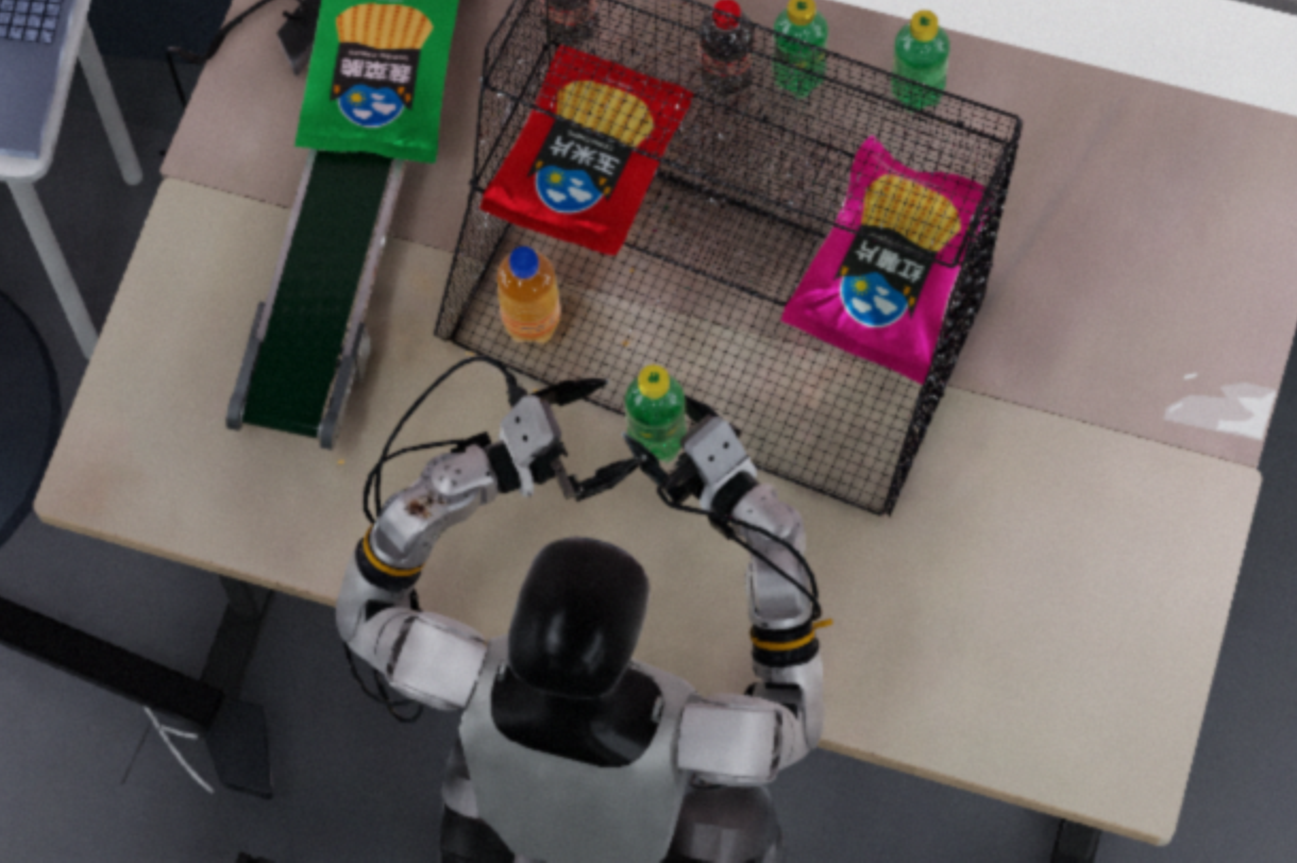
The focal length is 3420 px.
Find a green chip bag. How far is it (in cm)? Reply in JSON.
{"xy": [400, 83], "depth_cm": 361.1}
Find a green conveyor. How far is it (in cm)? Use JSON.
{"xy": [332, 256], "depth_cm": 355.8}
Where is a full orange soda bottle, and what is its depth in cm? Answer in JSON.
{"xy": [538, 313], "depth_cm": 350.2}
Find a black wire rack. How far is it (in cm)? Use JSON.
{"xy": [959, 322], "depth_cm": 341.6}
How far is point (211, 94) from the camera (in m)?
3.730
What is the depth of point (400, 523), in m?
3.222
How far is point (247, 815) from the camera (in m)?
4.188
